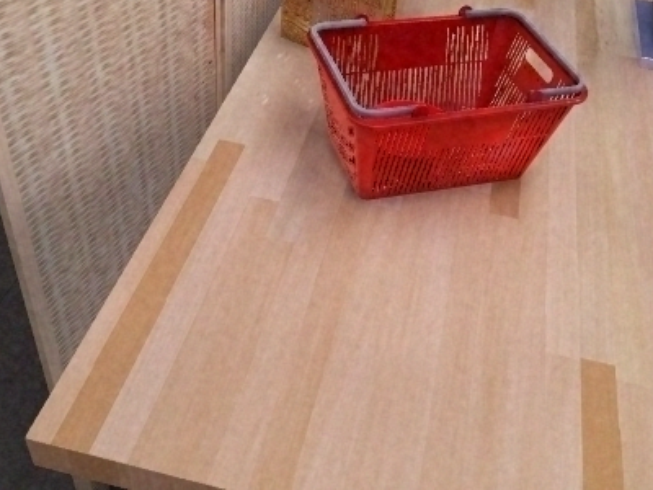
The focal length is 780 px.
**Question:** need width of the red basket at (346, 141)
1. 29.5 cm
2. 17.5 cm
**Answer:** 1. 29.5 cm

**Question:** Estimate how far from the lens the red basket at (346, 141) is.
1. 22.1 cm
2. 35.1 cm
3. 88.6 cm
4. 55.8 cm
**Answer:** 3. 88.6 cm

